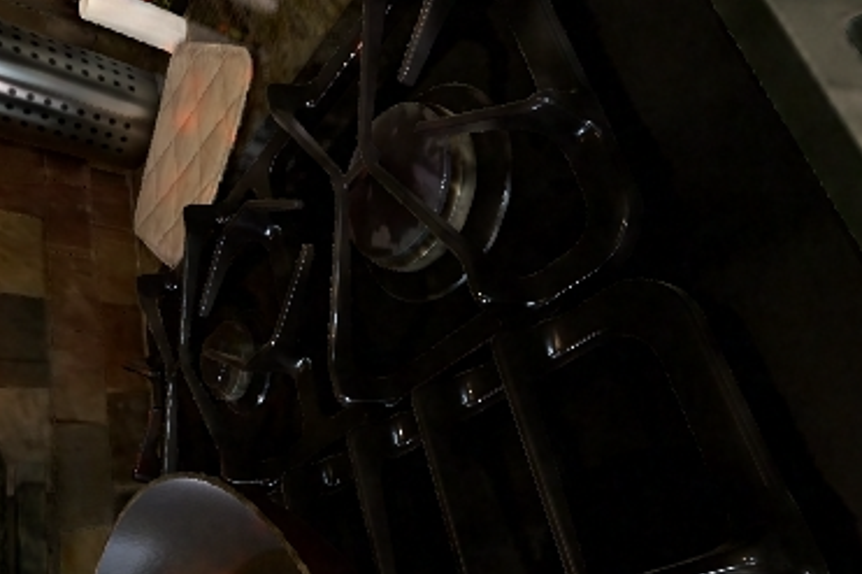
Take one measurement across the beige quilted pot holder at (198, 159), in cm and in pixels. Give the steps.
Actual span ≈ 20.7 cm
Opposite edges: (165, 264), (216, 44)
Span in pixels = sqrt((216 - 165)^2 + (264 - 44)^2) = 226 px
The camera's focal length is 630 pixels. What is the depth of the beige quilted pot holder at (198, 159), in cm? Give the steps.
Distance from the camera = focal length * actual span / span in pixels = 630 * 20.7 / 226 = 57.7 cm
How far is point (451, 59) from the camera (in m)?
0.356
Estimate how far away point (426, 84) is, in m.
0.370
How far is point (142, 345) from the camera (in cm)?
67.4
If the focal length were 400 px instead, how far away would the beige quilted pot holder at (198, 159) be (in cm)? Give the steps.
Distance from the camera = focal length * actual span / span in pixels = 400 * 20.7 / 226 = 36.6 cm
